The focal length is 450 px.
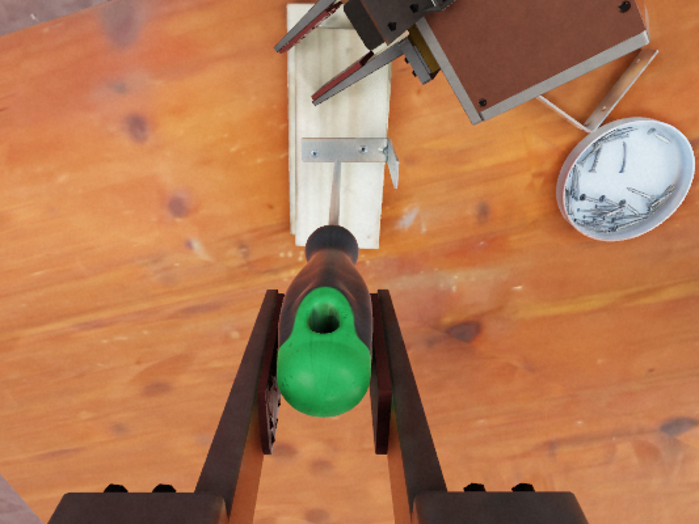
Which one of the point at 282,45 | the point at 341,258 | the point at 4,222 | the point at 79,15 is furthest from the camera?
the point at 4,222

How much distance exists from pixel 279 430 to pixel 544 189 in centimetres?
36.0

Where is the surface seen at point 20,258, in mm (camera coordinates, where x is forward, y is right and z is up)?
(400, -296, 3)

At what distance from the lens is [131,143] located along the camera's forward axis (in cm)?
35.3

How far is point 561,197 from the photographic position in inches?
14.09

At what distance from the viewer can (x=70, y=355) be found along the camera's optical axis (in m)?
0.45

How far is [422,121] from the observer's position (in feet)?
1.13

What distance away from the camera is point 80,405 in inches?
18.93

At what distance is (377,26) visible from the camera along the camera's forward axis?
7.90 inches

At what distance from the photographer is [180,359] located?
0.45 metres

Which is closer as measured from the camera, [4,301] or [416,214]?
[416,214]

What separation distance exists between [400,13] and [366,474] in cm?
48.3

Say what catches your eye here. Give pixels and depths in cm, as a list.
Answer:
- white screw bowl (640,173): 36.2 cm

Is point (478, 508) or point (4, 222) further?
point (4, 222)

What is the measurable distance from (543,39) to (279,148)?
20.5 cm

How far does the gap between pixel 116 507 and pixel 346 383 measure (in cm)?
4.9

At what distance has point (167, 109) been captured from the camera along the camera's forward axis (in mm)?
341

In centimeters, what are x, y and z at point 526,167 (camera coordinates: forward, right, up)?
(36.1, 13.9, 7.5)
